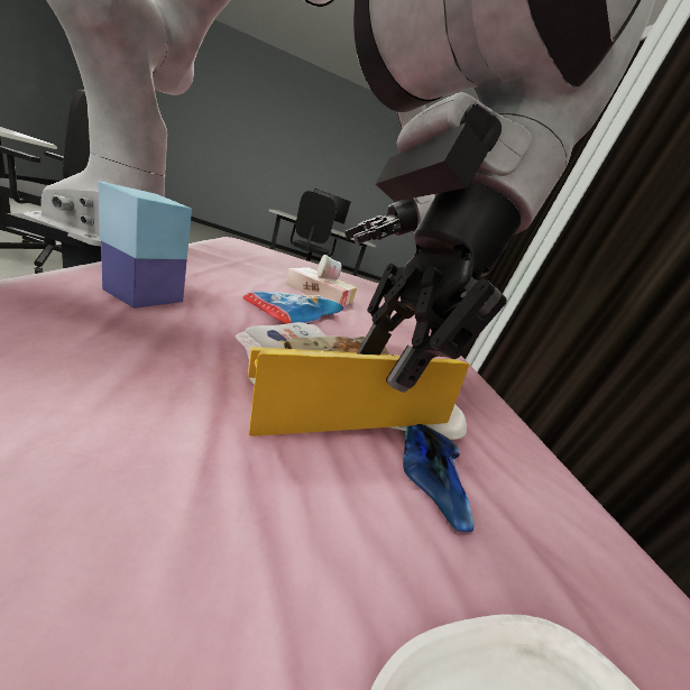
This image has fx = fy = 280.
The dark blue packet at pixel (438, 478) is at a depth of 248 millimetres.
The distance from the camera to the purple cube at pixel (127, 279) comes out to 348 millimetres.
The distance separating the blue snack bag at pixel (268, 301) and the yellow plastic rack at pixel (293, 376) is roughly 296 millimetres.
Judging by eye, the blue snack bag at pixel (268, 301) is 490 millimetres from the camera.
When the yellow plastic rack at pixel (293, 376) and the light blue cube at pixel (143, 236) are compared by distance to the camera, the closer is the yellow plastic rack.
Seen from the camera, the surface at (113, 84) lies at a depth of 410 millimetres.
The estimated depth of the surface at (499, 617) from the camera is 155 millimetres.
